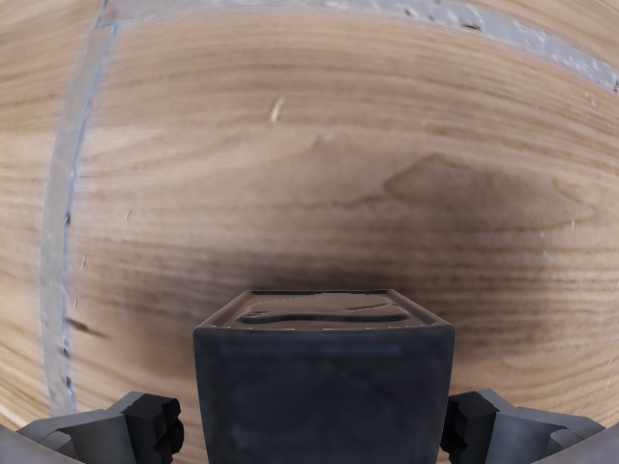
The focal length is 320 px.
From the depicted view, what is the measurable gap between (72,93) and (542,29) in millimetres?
250

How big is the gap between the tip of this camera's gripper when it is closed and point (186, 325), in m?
0.062

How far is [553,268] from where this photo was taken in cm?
11.2

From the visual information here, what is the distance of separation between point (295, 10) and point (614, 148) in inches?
7.21

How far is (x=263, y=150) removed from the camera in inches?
4.52

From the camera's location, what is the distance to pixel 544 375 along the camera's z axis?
11.1cm

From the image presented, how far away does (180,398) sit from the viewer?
0.368 ft

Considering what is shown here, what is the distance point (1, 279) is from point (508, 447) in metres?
0.228

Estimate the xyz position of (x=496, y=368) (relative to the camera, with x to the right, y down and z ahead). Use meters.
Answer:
(0.081, 0.059, 0.111)

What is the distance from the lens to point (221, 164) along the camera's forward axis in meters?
0.115

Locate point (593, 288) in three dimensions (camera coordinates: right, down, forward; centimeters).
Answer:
(14.2, 2.8, 11.2)

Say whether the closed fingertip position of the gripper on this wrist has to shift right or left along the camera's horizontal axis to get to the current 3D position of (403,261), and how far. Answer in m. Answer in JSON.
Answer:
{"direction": "right", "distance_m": 0.035}

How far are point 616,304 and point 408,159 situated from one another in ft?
0.477

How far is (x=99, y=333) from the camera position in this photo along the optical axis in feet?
0.371

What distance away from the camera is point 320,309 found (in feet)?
0.261

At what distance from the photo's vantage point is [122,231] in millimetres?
114

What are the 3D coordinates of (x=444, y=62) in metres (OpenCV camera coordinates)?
(0.058, -0.073, 0.115)

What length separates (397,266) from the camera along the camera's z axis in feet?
0.371

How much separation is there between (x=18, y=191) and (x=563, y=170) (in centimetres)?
27.1

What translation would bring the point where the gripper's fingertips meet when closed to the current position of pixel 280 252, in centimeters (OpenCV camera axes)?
(-1.0, -4.8, 3.4)

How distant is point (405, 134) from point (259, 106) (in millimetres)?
57

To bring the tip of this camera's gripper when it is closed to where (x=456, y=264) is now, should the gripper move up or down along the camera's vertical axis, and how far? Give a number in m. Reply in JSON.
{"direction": "up", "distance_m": 0.043}
